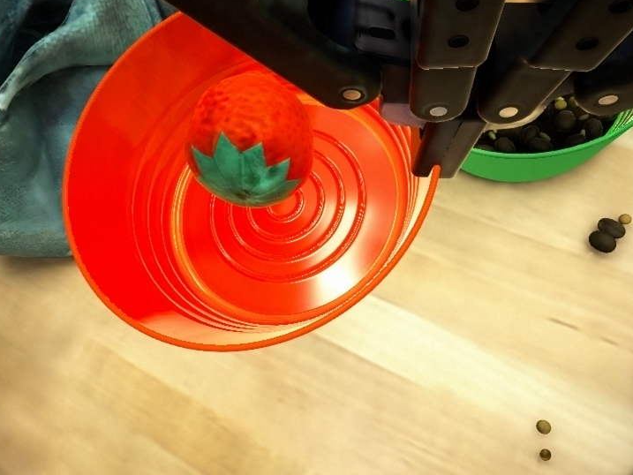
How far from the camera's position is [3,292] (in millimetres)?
320

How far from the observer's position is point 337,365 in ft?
0.849

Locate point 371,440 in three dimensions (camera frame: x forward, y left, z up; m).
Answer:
(0.246, -0.023, -0.086)

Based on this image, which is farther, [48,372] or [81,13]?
[48,372]

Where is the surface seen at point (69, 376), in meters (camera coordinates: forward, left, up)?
(0.293, 0.125, -0.070)

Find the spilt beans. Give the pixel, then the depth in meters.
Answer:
[606, 238], 0.240 meters

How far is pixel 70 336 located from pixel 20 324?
3.3cm

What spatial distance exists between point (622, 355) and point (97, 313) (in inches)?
9.66

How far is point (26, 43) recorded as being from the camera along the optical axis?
31.6 centimetres

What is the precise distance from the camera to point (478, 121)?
0.427 feet

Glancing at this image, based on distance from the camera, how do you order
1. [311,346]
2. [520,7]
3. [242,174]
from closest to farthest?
[520,7] < [242,174] < [311,346]

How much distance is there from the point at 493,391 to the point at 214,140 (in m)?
0.152

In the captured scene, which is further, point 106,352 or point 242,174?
point 106,352

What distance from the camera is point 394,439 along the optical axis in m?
0.243

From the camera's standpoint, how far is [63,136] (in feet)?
0.963

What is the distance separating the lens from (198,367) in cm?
27.6

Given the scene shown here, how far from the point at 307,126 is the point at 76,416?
0.193 metres

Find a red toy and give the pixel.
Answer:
(253,128)

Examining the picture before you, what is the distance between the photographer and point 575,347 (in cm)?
23.6
